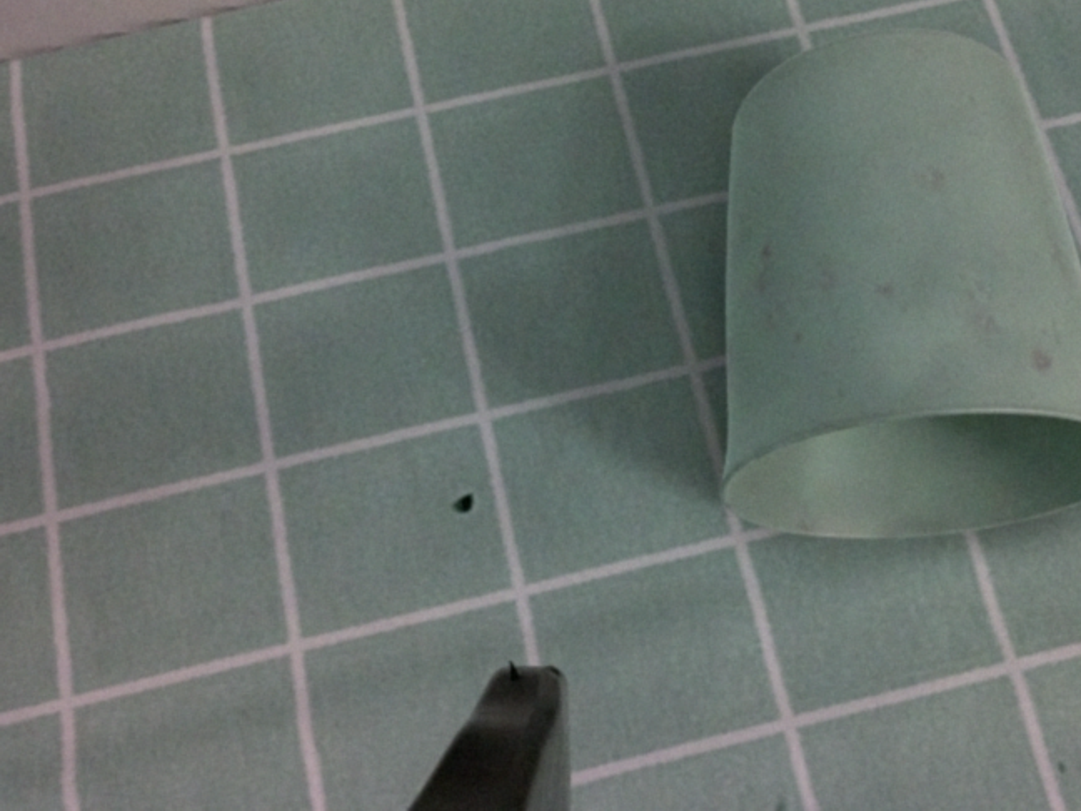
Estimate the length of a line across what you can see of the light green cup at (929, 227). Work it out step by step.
True size ≈ 10.3 cm
Opposite edges: (929, 30), (929, 535)
Size in pixels = 535 - 30 = 505 px
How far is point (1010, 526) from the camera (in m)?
0.27
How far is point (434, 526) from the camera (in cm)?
26.8
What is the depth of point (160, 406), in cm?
27.8
